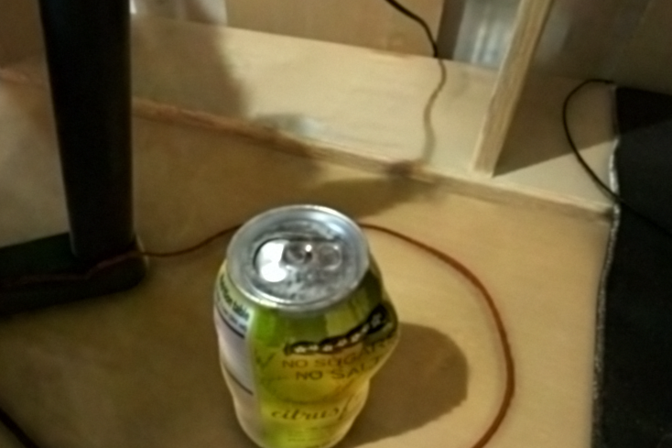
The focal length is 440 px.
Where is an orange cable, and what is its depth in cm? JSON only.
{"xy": [500, 415], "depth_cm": 23.7}
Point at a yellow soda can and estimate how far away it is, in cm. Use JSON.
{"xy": [295, 278], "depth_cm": 15.9}
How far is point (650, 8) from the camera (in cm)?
43.7
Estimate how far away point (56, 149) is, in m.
0.444
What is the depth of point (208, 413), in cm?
24.4
